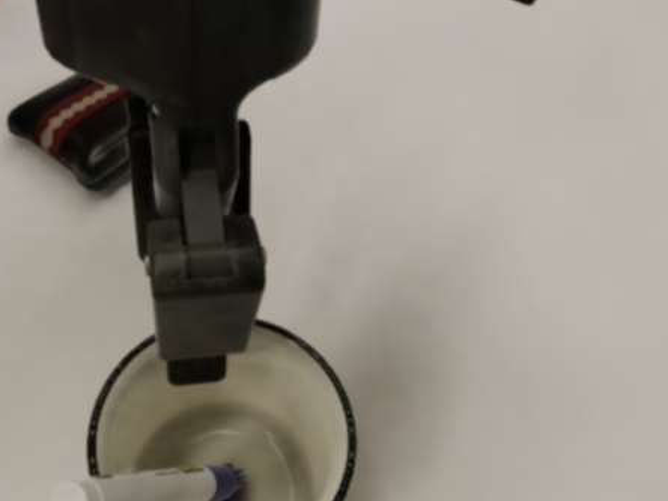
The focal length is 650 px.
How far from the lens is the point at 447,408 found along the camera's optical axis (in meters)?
0.35

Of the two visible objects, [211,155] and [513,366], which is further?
[513,366]

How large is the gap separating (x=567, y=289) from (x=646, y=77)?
251mm

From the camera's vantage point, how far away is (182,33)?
14.0 cm

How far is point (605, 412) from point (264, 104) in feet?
0.97

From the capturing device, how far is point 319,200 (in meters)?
0.42

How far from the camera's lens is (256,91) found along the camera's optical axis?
0.48m

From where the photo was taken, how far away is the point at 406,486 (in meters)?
0.32

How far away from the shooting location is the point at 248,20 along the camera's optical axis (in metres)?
0.14

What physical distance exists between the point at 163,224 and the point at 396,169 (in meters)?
0.31

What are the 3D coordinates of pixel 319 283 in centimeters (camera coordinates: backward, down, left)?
(-38.5, 1.9, 0.9)

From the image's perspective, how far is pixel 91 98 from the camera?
1.341ft

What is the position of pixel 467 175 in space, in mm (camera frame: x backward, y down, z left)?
(-458, -52, -91)

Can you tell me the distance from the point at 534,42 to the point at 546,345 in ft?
0.98

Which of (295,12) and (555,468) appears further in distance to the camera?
(555,468)

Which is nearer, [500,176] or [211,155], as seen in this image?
[211,155]

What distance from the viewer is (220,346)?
0.19m
